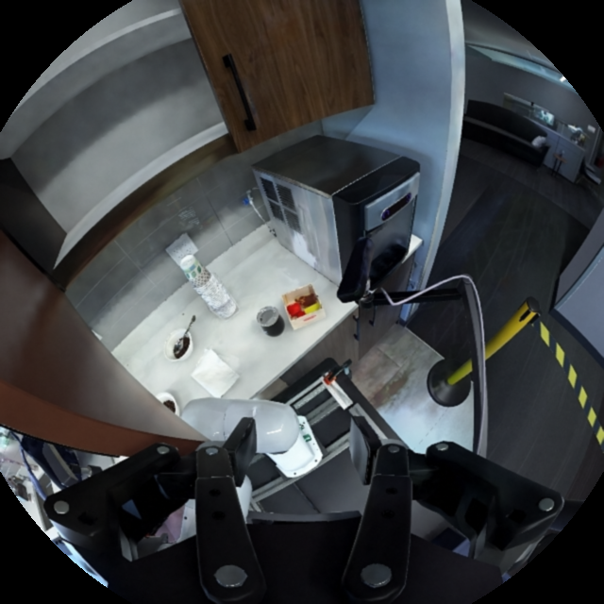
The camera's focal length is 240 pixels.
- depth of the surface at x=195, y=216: 88.4 cm.
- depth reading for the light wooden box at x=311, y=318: 88.4 cm.
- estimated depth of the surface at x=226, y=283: 112.5 cm.
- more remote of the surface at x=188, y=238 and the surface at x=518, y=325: The surface at x=188, y=238.
